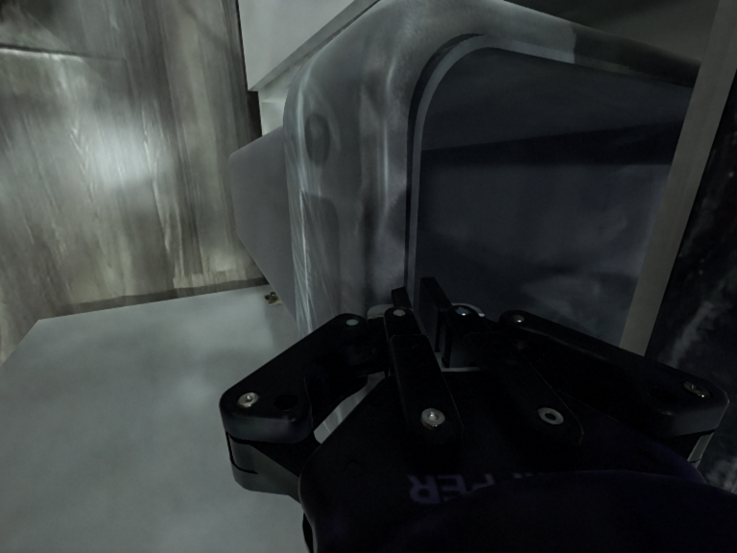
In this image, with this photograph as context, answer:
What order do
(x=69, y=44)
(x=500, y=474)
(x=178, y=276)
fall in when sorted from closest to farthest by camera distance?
(x=500, y=474) → (x=69, y=44) → (x=178, y=276)

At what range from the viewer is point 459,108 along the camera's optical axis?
276 mm

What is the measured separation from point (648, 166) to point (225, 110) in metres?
0.796

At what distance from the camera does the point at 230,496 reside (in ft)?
0.946

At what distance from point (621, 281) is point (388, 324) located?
0.546 m

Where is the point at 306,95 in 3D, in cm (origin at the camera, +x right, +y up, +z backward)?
(-3.2, 9.1, -16.5)

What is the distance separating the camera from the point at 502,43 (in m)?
0.143

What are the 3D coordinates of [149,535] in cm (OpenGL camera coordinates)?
(-17.6, -20.7, -25.4)

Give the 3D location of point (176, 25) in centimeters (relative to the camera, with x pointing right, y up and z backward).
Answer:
(-39.5, 51.1, -65.2)

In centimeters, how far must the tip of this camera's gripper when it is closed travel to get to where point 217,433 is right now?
31.0

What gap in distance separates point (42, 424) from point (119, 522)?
19.1cm

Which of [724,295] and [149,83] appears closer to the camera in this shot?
[724,295]

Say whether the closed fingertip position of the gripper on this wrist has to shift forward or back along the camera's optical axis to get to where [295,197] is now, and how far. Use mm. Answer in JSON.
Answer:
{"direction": "forward", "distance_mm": 29}

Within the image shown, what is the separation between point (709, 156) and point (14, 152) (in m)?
0.923

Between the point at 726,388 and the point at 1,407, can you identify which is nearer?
the point at 726,388

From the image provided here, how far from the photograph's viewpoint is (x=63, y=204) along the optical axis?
2.084ft

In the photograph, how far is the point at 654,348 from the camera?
0.149 m

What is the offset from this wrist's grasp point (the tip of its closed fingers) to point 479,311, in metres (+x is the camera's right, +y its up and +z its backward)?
(0.025, -0.005, 0.034)

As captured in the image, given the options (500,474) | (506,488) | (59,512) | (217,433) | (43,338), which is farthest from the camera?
(43,338)

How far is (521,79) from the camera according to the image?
0.640ft

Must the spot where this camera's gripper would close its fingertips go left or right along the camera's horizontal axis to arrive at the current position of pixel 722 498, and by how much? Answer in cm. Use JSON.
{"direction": "right", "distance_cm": 1.9}

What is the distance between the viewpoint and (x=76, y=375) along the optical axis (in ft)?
1.439

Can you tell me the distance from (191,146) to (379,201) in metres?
0.759

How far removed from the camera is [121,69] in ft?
2.054

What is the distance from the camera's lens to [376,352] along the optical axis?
12.2 cm

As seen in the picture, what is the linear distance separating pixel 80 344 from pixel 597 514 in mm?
698
